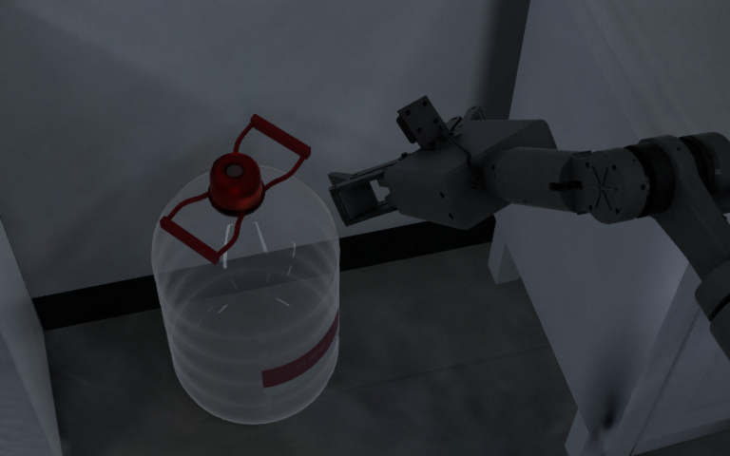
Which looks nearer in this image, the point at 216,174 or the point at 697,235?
the point at 697,235

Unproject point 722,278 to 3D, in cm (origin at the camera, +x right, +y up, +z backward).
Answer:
(20.7, -2.9, -72.0)

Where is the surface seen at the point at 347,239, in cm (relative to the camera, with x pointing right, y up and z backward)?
(-3.0, -2.0, -210.6)

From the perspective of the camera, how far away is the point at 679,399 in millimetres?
1676

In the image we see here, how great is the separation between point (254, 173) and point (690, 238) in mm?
952

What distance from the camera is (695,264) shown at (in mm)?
758

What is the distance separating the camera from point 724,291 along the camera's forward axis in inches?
28.26

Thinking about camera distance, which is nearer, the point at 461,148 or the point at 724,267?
the point at 724,267

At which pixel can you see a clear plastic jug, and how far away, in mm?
(268, 354), 1784 mm

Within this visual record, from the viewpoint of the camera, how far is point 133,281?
2049 millimetres

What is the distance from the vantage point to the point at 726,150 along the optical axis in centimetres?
78.3

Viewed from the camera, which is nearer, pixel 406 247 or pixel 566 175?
pixel 566 175

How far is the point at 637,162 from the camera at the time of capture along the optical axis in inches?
29.71

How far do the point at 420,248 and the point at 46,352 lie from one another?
0.658 metres

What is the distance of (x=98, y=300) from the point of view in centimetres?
205.6

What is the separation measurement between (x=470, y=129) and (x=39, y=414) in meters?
1.030

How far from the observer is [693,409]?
1.736m

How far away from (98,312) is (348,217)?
1.197 metres
